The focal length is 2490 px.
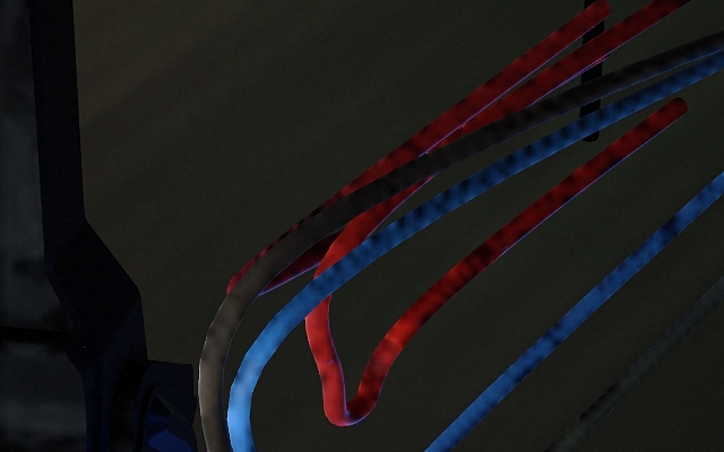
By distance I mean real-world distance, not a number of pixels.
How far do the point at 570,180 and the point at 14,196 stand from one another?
0.788 feet

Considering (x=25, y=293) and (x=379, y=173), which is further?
(x=25, y=293)

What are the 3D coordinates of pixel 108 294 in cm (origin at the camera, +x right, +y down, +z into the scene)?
(-7.7, 2.1, 75.5)

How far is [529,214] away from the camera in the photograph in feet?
1.703

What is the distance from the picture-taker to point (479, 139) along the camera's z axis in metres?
0.439

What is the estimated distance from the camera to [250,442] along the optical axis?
1.326 ft

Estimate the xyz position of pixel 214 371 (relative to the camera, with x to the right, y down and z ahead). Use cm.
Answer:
(-2.3, 2.3, 39.5)

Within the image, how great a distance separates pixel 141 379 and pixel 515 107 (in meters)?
0.292

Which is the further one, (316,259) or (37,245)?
(37,245)

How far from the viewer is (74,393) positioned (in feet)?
2.399

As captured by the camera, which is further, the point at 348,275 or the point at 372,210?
the point at 372,210

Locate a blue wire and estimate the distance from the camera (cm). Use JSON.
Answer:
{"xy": [492, 175], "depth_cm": 44.3}

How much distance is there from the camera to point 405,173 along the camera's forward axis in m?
0.422

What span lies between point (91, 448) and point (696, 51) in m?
0.299

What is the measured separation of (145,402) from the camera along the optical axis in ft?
2.495

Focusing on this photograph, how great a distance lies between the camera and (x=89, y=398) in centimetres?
73.7

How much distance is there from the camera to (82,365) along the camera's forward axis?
0.729 meters

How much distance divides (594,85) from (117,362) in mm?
314
